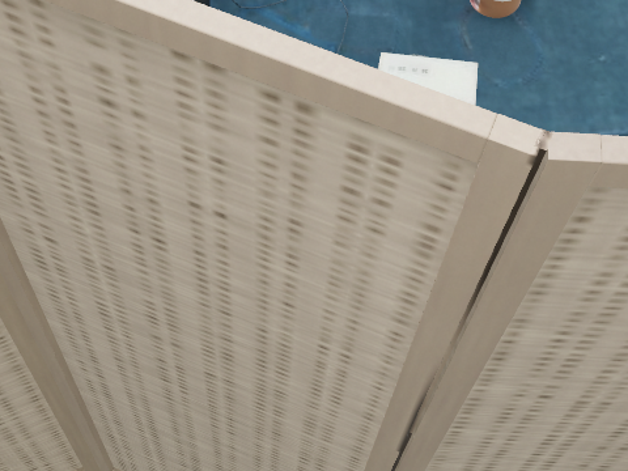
range to the spot at (x=347, y=18): 190.0 centimeters
nearer to lens (the spot at (x=96, y=59) / the spot at (x=50, y=229)): The spot at (x=96, y=59)
depth to the spot at (x=217, y=110): 89.1 centimeters
depth to the spot at (x=454, y=212): 88.9 centimeters
range the spot at (x=347, y=18) to the spot at (x=32, y=162): 86.8 centimeters
camera-to-spot at (x=32, y=162) distance: 111.9 centimeters
the spot at (x=374, y=421) depth (from camera): 141.3 centimeters
